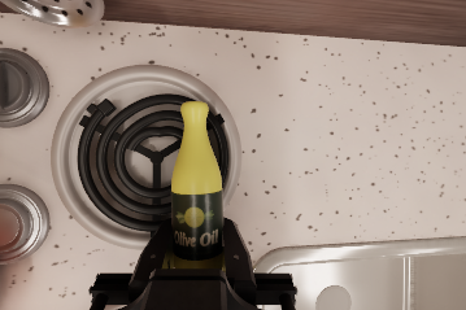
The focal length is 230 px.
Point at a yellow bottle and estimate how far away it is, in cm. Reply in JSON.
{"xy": [201, 193], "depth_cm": 13.2}
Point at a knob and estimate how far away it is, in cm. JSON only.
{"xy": [18, 83], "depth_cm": 15.5}
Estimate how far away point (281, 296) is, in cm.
11.2
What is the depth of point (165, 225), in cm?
14.5
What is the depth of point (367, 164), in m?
0.200
